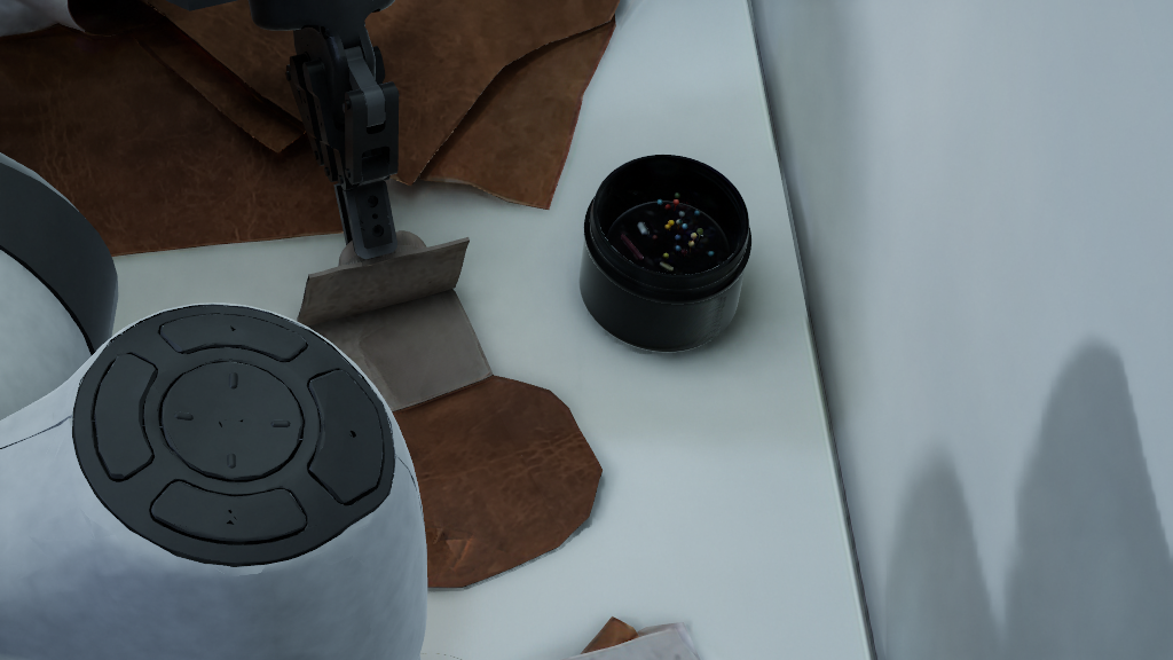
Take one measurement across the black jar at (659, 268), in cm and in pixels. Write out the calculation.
Physical span ≈ 10.7 cm
Opposite edges: (640, 348), (686, 156)
Span in the image = sqrt((686 - 640)^2 + (348 - 156)^2) = 197 px
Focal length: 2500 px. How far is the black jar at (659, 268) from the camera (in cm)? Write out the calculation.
Depth = focal length * physical span / span in the image = 2500 * 10.7 / 197 = 135.8 cm
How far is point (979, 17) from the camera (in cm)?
102.8
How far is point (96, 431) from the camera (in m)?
0.543
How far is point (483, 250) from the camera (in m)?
1.393
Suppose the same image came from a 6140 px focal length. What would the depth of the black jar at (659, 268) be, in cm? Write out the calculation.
Depth = focal length * physical span / span in the image = 6140 * 10.7 / 197 = 333.5 cm
